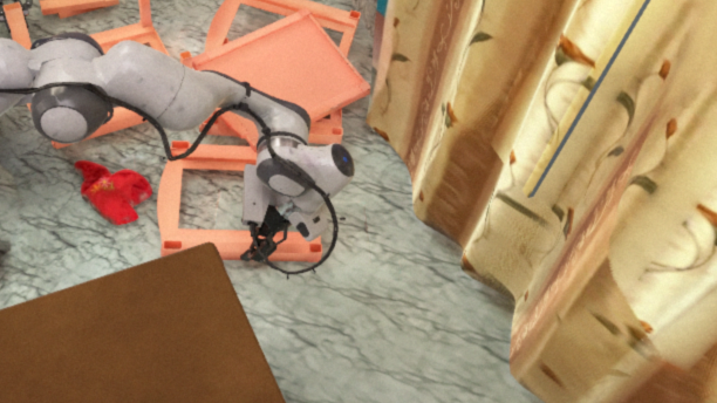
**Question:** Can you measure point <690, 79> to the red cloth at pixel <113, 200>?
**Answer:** Approx. 3.9 ft.

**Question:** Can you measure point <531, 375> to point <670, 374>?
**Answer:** Approx. 1.0 ft.

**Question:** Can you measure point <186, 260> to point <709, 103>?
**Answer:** Approx. 2.5 ft.

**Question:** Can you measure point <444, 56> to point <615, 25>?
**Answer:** Approx. 1.5 ft.

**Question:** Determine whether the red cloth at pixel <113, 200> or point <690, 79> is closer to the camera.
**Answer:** Point <690, 79>.

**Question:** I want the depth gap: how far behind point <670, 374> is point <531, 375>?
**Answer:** Approx. 0.8 ft.

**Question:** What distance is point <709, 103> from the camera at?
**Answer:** Approx. 3.0 ft.

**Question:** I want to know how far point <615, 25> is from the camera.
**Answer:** Approx. 3.5 ft.

